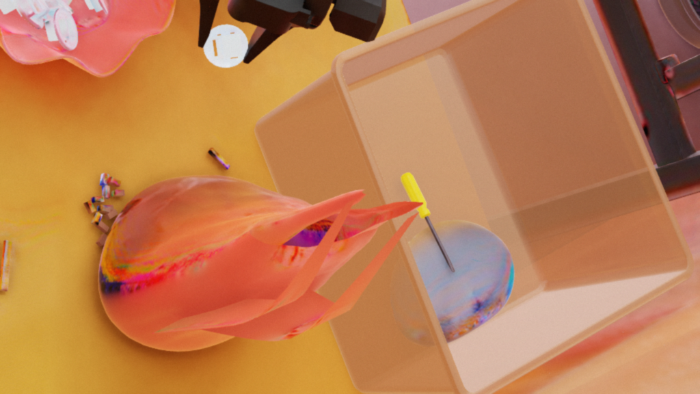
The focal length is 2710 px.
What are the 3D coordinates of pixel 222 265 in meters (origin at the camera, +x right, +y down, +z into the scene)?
(-0.092, 0.049, 1.955)

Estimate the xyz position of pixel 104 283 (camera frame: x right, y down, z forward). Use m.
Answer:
(-0.188, 0.066, 2.072)

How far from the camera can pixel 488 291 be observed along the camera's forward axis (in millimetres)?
2342

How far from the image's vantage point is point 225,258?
6.395 ft

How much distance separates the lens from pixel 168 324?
204.1 centimetres

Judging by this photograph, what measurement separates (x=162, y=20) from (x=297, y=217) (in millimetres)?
283

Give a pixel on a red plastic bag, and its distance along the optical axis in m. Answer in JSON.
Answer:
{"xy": [202, 293], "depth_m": 1.990}

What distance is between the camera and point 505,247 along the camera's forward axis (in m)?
2.379

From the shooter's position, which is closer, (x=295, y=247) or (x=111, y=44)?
(x=295, y=247)

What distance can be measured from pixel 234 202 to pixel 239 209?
39mm

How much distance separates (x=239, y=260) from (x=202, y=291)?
0.183 ft

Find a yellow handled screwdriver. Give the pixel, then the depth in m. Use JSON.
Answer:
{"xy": [405, 177], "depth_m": 2.332}

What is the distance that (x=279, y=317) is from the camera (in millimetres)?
2015

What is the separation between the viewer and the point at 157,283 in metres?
2.009

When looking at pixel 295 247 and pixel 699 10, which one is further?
pixel 699 10

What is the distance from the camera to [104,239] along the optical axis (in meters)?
2.109

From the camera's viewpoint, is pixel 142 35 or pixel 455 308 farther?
pixel 455 308

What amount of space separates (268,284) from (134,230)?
0.139m

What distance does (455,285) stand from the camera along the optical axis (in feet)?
7.602
